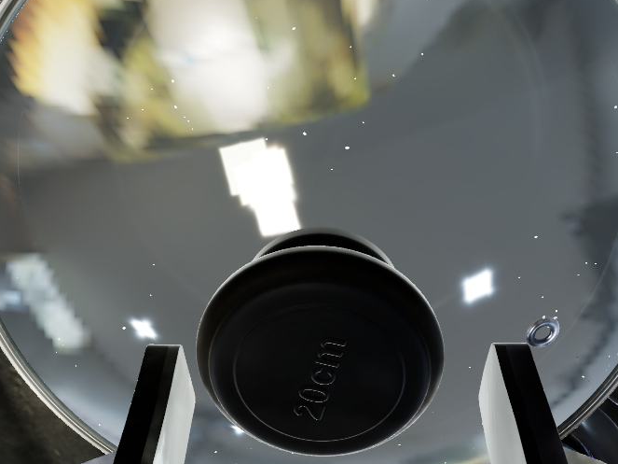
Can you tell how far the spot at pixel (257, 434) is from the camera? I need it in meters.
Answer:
Depth: 0.129 m.
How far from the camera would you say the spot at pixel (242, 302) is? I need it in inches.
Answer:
The camera is 4.5 in from the spot at pixel (242, 302).
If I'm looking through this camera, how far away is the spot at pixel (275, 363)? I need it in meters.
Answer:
0.119 m from the camera.
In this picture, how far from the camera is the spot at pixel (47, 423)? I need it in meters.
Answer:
About 0.345 m from the camera.
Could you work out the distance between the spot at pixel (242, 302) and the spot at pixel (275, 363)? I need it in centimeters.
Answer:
About 1.5 cm, straight-line.
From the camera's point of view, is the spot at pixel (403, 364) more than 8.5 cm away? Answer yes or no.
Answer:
yes
